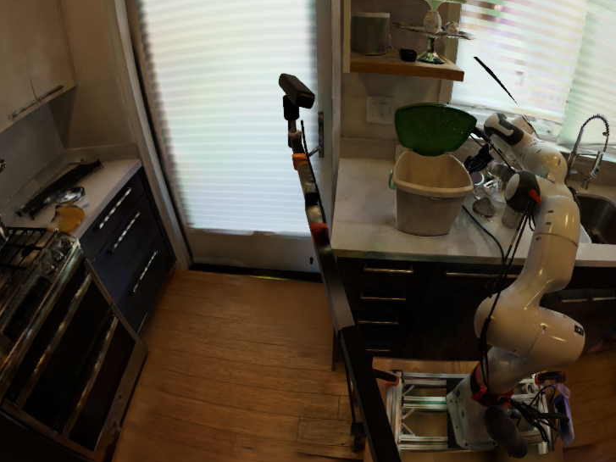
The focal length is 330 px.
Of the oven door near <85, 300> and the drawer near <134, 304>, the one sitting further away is the drawer.
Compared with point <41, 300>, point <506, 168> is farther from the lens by 37.5 cm.
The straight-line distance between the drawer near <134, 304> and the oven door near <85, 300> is 51.8 cm.
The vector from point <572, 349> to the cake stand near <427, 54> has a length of 100.3 cm.
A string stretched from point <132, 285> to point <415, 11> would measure 194.6 cm.
